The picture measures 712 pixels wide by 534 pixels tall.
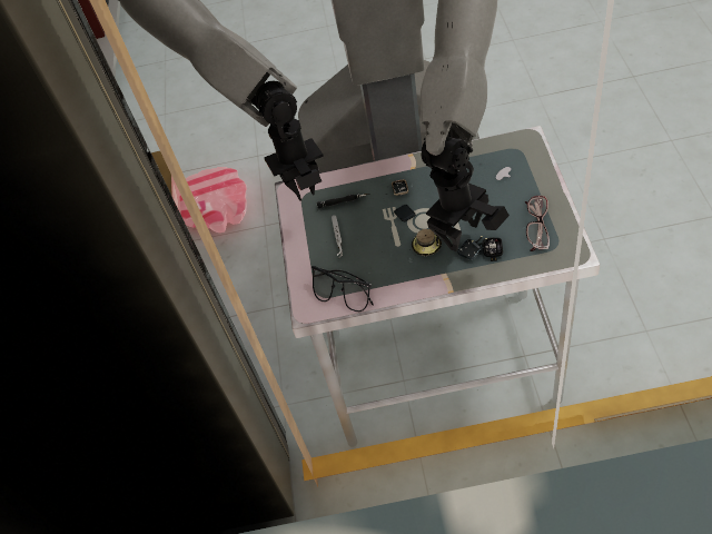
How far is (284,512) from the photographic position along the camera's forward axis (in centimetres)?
184.1

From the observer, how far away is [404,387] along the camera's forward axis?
6.723 ft

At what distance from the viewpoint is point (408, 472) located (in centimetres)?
190.8

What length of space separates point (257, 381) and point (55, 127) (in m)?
0.964

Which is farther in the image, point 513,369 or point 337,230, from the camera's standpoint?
point 513,369

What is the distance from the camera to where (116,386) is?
1319 millimetres

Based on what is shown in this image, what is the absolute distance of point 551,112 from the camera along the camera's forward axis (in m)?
2.588

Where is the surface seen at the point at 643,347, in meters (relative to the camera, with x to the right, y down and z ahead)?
(0.740, 0.208, 2.021)

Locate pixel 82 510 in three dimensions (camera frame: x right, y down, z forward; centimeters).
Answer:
(-58.1, 51.7, 167.0)

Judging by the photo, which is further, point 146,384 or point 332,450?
point 332,450

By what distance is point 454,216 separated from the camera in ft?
4.729

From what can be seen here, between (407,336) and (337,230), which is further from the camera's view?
(407,336)

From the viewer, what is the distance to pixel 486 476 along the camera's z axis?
6.146ft

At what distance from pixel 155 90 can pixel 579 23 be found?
1.584m

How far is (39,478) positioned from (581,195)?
165.8cm

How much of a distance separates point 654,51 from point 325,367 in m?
1.782

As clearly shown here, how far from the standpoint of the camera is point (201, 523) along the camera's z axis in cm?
182.0
